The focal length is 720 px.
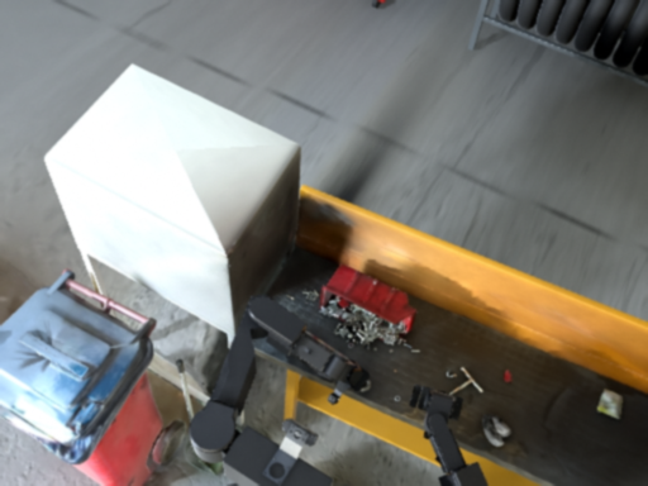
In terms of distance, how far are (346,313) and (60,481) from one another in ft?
5.065

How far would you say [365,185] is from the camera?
4.050 m

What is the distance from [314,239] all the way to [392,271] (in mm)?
292

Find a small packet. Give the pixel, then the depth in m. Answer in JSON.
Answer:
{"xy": [608, 396], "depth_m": 2.291}

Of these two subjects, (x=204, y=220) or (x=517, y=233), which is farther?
(x=517, y=233)

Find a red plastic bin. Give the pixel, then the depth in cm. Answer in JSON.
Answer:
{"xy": [353, 280], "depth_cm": 233.7}

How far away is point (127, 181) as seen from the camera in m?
2.227

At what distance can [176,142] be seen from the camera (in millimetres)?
2334

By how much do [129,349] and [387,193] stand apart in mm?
2016

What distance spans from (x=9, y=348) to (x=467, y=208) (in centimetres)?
252.4

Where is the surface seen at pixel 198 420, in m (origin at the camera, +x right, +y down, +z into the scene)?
(-0.324, 0.457, 1.842)

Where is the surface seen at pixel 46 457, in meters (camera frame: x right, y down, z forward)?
(-1.186, 0.916, 3.061)

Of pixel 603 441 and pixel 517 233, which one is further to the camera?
pixel 517 233

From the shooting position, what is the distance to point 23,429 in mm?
2279

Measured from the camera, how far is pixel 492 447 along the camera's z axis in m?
2.181

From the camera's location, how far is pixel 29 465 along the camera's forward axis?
9.967 ft

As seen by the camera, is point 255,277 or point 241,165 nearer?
point 241,165

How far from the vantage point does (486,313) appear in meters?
2.364

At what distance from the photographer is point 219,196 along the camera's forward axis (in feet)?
7.279
